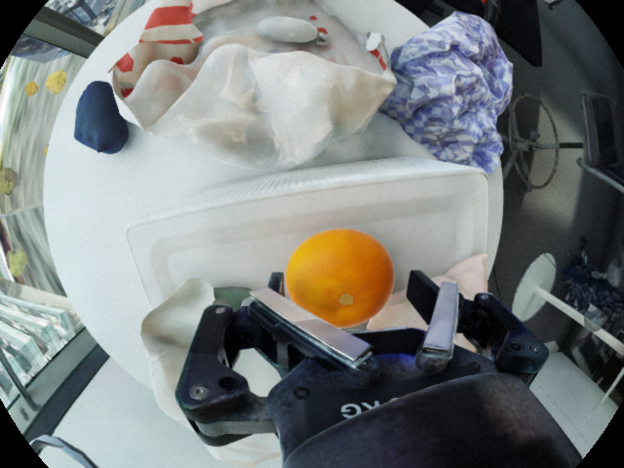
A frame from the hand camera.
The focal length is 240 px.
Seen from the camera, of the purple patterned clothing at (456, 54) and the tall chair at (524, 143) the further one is the tall chair.
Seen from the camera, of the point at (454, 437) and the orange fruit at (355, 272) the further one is the orange fruit at (355, 272).
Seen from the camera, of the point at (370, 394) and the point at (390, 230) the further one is the point at (390, 230).
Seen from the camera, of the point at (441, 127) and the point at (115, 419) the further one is the point at (115, 419).
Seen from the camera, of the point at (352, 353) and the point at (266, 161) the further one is the point at (266, 161).
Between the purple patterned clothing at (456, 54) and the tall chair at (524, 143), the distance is 1.126 metres.
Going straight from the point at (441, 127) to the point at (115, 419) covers 1.290 metres.
